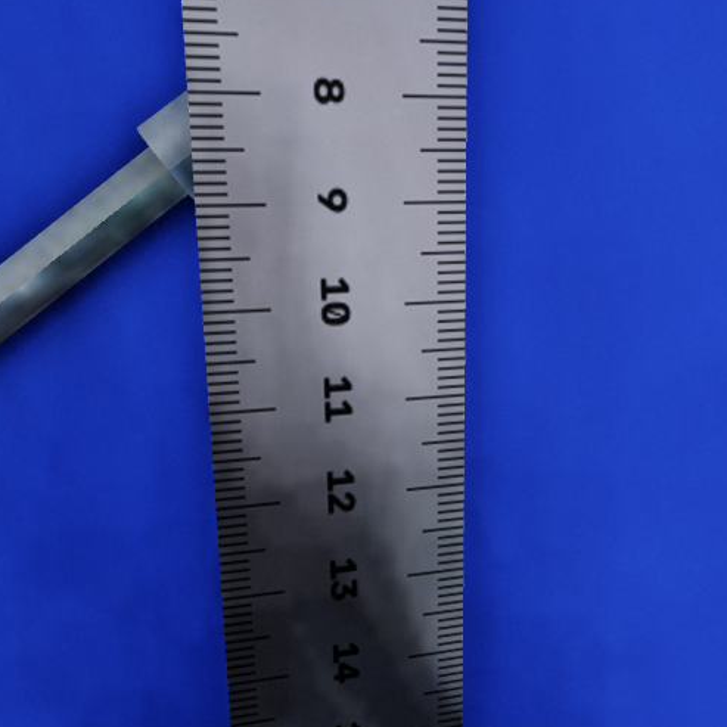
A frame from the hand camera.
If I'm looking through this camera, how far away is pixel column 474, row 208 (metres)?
It's 0.104 metres away.

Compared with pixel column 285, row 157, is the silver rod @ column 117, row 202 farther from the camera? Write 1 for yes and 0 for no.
1

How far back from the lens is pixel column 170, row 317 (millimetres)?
103 millimetres or so.

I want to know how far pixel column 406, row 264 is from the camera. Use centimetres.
It's 6.9 centimetres away.

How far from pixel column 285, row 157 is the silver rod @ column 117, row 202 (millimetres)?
Looks like 38 millimetres.

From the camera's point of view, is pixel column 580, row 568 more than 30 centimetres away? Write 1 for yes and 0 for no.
0

